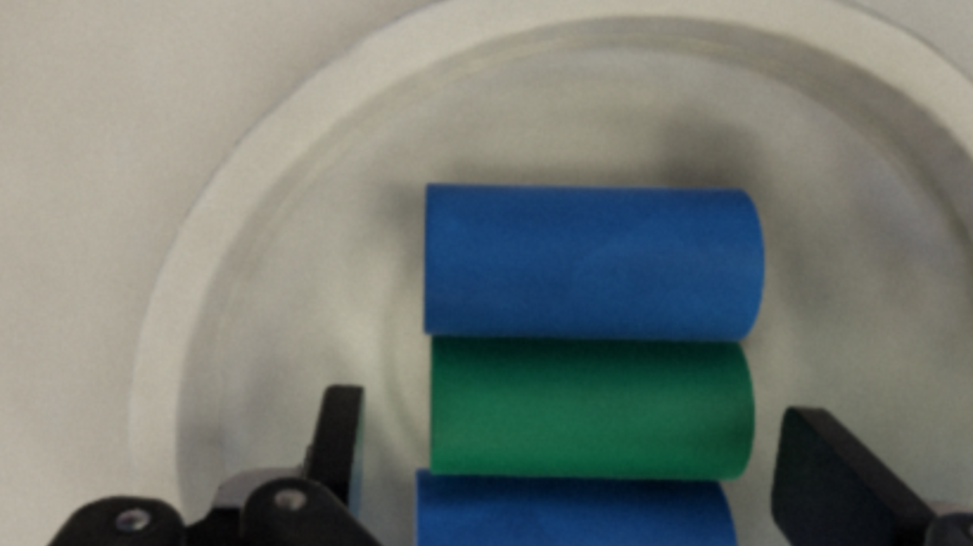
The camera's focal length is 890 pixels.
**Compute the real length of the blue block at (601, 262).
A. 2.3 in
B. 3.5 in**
A

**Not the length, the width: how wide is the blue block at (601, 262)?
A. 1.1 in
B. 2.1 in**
A

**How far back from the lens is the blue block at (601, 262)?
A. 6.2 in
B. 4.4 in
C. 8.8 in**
A

